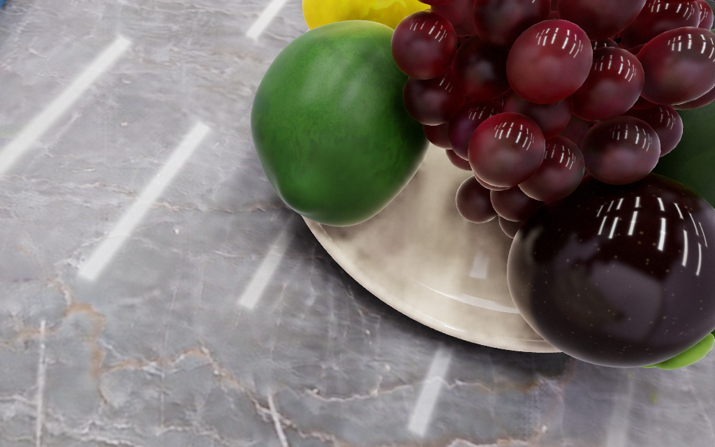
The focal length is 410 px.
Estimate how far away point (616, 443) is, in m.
0.153
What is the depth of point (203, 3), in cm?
23.0
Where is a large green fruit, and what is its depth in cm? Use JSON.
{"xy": [352, 106], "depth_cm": 12.0}
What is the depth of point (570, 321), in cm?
11.8
